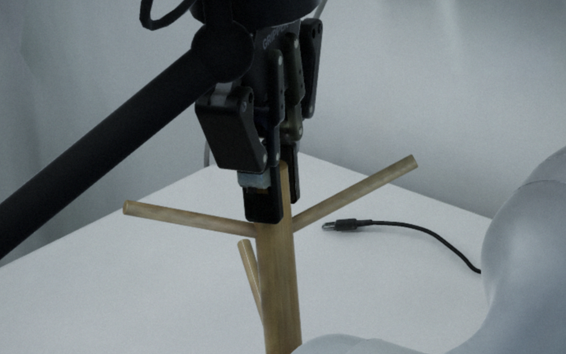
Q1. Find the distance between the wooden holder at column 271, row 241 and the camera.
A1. 4.2 ft.

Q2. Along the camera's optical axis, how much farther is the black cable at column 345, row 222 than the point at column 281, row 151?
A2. About 2.4 ft.

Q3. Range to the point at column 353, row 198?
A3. I'd say 4.2 ft.

